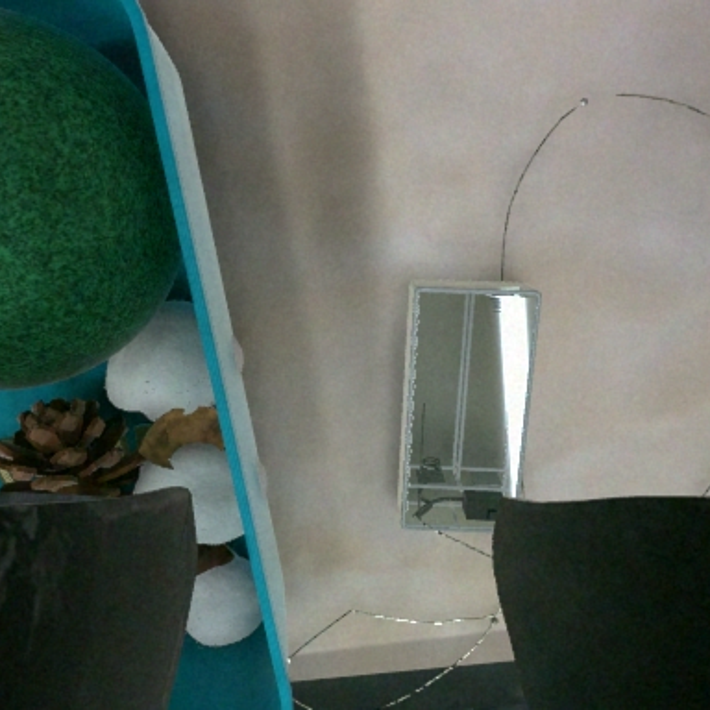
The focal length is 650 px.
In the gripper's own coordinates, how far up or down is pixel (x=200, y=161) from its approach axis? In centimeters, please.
The gripper's vertical error to pixel (x=200, y=161), expressed in its own frame, is 1.8 cm up.
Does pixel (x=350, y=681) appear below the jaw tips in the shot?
Yes.
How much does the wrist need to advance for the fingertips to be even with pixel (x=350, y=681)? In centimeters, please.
Roughly 7.3 cm.
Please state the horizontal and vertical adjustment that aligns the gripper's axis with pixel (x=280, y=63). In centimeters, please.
To center pixel (x=280, y=63) on the tool axis, the gripper moves 1.5 cm to the left and 4.2 cm up.
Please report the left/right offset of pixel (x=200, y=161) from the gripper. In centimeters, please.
Should be 3.7 cm to the left.
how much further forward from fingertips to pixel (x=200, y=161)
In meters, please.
Close to 0.110 m.
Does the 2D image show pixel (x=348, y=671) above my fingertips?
No.
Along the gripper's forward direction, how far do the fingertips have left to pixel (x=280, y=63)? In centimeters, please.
Roughly 11.7 cm ahead of the tips.
